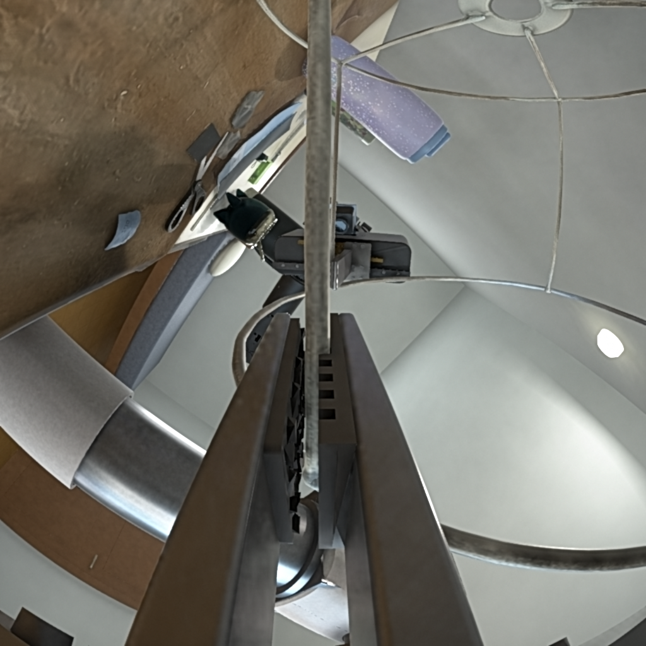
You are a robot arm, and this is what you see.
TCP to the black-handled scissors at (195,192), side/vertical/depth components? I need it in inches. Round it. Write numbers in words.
Left seven inches, up two inches, forward sixteen inches.
